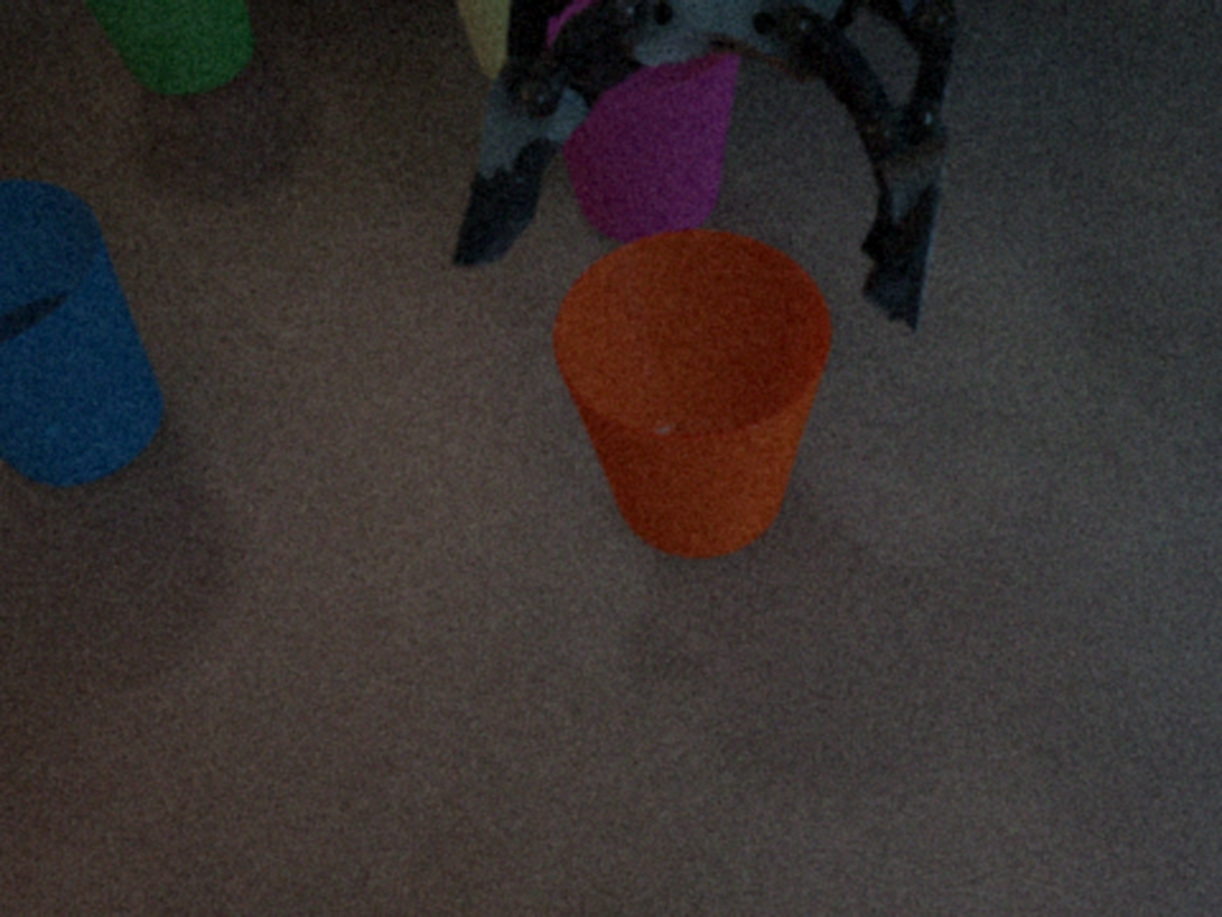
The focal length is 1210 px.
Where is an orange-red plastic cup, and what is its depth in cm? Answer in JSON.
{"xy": [675, 317], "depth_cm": 39.0}
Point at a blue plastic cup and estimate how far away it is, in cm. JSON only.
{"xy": [21, 291], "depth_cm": 42.8}
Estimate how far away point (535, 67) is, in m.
0.317
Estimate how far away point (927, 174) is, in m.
0.289
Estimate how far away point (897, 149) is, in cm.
29.9
